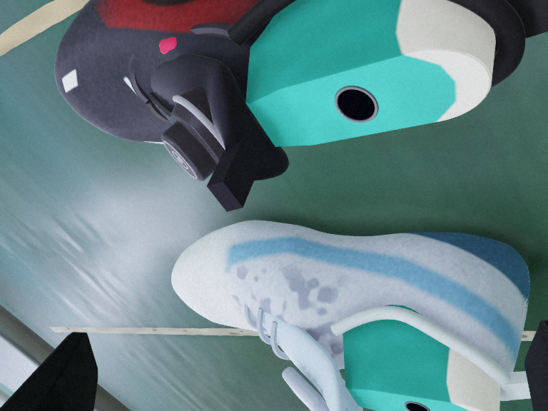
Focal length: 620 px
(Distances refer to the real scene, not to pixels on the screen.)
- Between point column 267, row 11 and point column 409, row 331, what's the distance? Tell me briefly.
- They're about 18.9 centimetres apart.
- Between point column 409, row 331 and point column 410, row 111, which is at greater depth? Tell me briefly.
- Point column 409, row 331 is the farther one.
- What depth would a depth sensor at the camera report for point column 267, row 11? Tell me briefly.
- Point column 267, row 11 sits about 20.9 centimetres away.
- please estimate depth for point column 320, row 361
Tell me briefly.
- 33.4 centimetres, roughly.
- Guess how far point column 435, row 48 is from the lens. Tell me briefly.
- Close to 15.9 centimetres.
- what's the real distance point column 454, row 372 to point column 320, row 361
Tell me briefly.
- Approximately 7.1 centimetres.
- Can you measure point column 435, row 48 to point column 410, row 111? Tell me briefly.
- Somewhere around 2.2 centimetres.
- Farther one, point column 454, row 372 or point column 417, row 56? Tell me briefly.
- Point column 454, row 372 is the more distant one.
